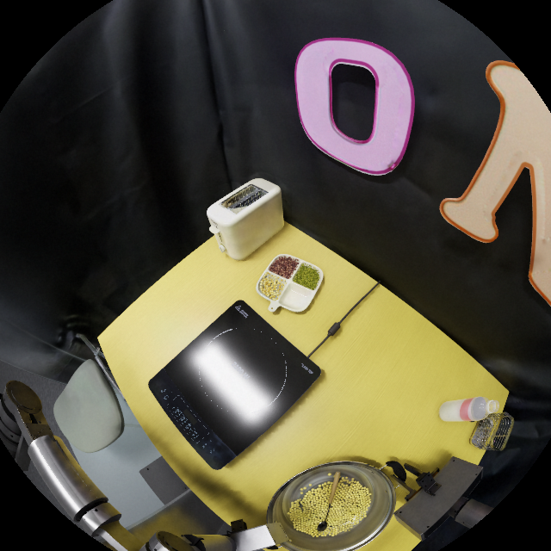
Question: Is it the case that the black induction cooktop at [264, 378] is closer to the camera than the white toaster at [248, 208]? Answer yes or no.
Answer: yes

Question: The spot at [257, 380] is how far from the camera? In centimeters, please.
Answer: 46.0 cm

Question: For the stool at [98, 414] and the spot at [229, 382], which is farther from the camera?
Answer: the stool at [98, 414]

Question: Find the distance between the spot at [257, 380] and the white divided dish at [299, 301]. In centimeters, please.
Answer: 25.2 cm

Question: Estimate how far from the lens the silver steel pot at [373, 476] is. In centimeters, please.
Answer: 32.0 cm

Question: Check whether the bottle at [459, 413] lies at a greater depth than the spot at [427, 322]. Answer yes or no.
Answer: no

Question: Report the depth value at the white divided dish at [299, 301]. In centimeters, please.
Answer: 61.7 cm

